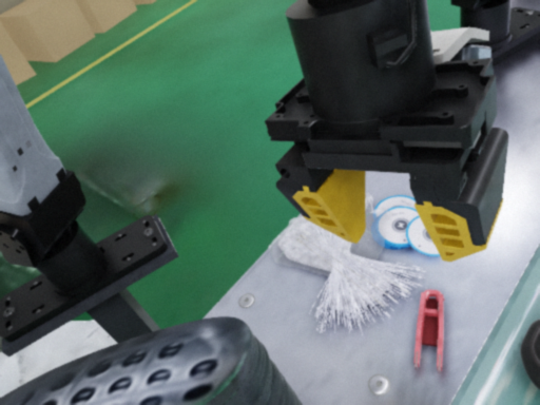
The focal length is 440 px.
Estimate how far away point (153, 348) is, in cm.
19.6
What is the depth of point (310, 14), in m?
0.173
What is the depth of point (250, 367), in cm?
17.8
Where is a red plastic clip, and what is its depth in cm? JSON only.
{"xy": [423, 336], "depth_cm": 36.7}
